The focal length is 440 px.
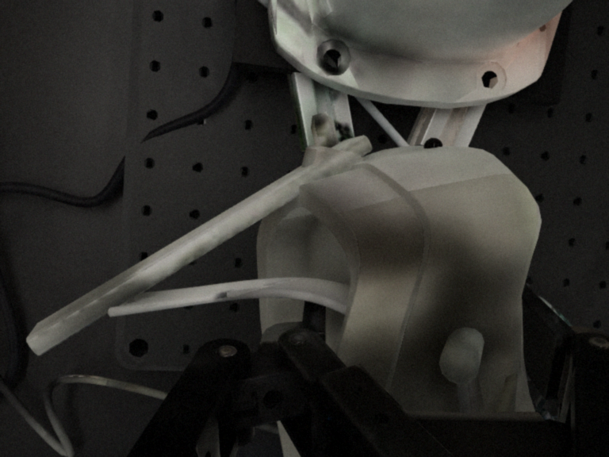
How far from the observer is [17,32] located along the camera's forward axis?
23.1 cm

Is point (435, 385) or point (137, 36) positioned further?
point (137, 36)

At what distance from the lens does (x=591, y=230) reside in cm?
27.1

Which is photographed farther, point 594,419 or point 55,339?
point 55,339

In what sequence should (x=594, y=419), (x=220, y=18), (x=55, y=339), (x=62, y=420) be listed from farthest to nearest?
1. (x=62, y=420)
2. (x=220, y=18)
3. (x=55, y=339)
4. (x=594, y=419)

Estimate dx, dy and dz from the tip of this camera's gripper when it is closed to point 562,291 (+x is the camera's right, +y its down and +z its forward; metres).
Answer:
(0.121, 0.012, 0.104)

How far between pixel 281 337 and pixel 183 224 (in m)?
0.14

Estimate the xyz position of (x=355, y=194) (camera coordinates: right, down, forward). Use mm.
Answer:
(14, -9, 122)

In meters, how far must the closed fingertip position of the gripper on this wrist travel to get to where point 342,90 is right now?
0.11

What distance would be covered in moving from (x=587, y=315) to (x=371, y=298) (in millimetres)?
226

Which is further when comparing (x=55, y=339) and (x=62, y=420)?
(x=62, y=420)

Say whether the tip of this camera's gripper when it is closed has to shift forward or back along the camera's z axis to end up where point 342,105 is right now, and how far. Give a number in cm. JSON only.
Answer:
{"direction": "forward", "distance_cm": 5.0}

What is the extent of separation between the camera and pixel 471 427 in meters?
0.09

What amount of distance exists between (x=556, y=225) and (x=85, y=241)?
279mm

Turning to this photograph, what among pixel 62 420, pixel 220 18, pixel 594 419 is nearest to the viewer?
pixel 594 419

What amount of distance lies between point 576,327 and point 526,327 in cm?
1.4

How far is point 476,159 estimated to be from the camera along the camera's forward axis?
12.4 centimetres

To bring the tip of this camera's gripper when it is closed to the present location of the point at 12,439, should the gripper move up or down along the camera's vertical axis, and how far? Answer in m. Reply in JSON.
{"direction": "down", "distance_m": 0.093}

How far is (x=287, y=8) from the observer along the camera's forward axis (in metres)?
0.20

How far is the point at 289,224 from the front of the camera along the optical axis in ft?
0.54

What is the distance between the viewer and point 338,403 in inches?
3.44

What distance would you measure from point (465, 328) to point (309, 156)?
0.07m

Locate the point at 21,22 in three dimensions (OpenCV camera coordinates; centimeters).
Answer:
(-15.0, -10.9, 23.1)

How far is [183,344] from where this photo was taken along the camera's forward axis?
245 millimetres

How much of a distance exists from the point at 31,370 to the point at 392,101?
24.7cm

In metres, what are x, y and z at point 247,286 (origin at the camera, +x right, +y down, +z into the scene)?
(-0.018, 0.018, 0.133)

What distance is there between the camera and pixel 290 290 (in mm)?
131
